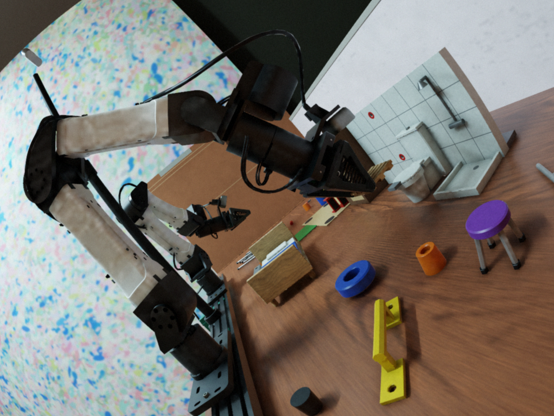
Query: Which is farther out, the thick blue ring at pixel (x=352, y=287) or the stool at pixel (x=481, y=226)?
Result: Between the thick blue ring at pixel (x=352, y=287) and the stool at pixel (x=481, y=226), the greater distance from the camera belongs to the thick blue ring.
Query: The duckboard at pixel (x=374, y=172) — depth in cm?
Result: The distance between the lens and the duckboard at pixel (x=374, y=172) is 41.7 cm.
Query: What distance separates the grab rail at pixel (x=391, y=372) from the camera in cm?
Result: The estimated depth of the grab rail at pixel (x=391, y=372) from the camera is 21.0 cm.
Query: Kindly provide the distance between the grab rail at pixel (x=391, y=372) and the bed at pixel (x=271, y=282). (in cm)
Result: The straight-line distance between the grab rail at pixel (x=391, y=372) and the bed at pixel (x=271, y=282) is 33.6 cm.
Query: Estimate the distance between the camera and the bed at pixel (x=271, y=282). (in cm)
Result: The distance between the lens and the bed at pixel (x=271, y=282) is 52.7 cm.
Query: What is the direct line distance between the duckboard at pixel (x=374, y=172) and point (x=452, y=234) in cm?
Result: Straight-line distance, the duckboard at pixel (x=374, y=172) to point (x=452, y=234): 15.0 cm.
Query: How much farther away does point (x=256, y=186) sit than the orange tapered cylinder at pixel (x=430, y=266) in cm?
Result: Point (x=256, y=186) is more remote from the camera than the orange tapered cylinder at pixel (x=430, y=266) by 122.3 cm.
